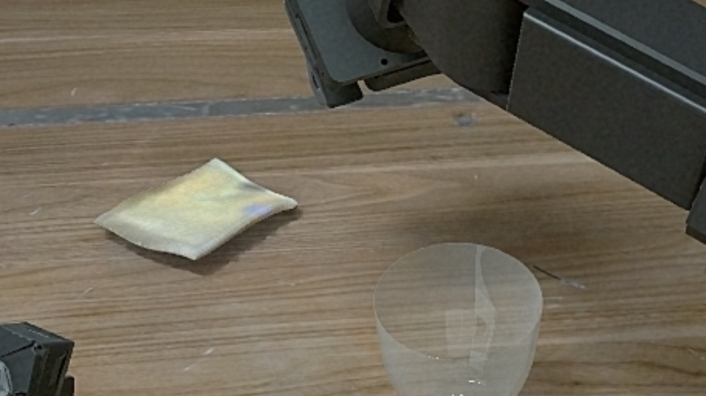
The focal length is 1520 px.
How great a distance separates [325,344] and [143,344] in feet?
0.362

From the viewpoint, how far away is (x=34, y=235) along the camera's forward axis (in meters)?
1.018

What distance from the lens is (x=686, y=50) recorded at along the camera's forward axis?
2.108ft

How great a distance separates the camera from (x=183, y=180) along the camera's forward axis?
1041 millimetres

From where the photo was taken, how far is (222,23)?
1.199 metres

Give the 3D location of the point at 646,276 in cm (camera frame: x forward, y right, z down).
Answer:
(96.5, 18.8, 5.0)

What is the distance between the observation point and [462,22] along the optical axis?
2.269ft

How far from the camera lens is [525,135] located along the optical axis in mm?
1081

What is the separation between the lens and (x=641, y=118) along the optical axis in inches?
25.89

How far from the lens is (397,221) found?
1.015m

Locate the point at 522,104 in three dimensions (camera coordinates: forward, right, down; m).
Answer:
(0.700, 0.078, -0.043)
